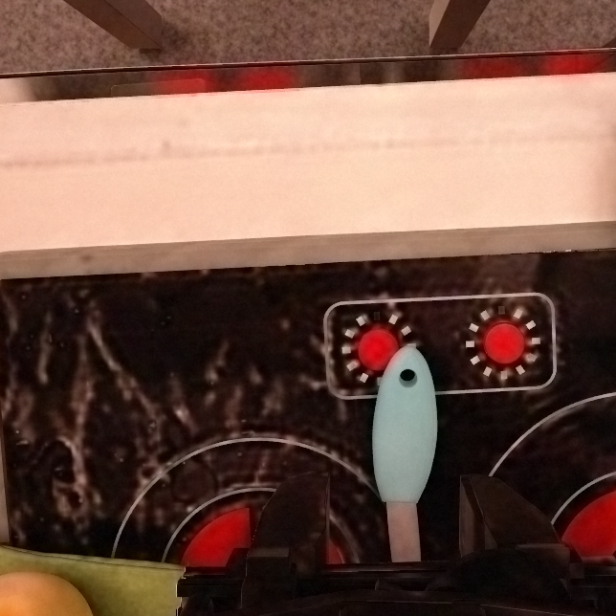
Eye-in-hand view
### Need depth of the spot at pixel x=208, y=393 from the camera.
204 millimeters

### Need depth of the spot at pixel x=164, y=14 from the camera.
812 millimeters

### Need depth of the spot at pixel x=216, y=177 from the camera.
198 millimeters

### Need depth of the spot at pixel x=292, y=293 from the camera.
197 millimeters

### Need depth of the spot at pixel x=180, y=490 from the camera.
209 millimeters

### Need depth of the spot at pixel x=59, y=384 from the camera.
207 millimeters

